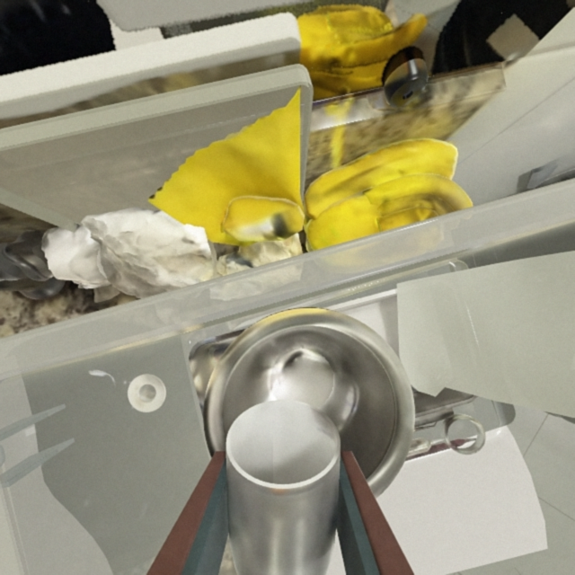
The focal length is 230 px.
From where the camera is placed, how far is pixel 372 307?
183mm

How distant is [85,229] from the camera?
0.628 ft

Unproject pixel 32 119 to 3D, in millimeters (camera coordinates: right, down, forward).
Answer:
(-128, -85, 117)

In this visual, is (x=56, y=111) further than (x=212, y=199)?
No

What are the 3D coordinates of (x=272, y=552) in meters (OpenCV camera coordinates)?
(-0.004, 0.070, 0.062)

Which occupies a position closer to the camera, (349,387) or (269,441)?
(269,441)

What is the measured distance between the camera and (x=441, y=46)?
0.422ft

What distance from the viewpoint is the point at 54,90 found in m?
0.106

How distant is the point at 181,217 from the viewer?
0.180 meters

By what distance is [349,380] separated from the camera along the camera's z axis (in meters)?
0.165

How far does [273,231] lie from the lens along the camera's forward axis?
17.5 centimetres

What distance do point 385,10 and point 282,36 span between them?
48mm

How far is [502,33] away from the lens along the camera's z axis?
0.424 ft

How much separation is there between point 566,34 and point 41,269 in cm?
40.4

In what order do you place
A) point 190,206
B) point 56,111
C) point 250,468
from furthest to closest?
1. point 190,206
2. point 56,111
3. point 250,468

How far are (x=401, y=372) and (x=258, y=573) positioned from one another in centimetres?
9.7

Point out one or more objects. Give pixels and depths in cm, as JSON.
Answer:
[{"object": "paper wad", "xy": [65, 262], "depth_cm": 18.1}, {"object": "small cup", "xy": [284, 528], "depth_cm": 6.0}]
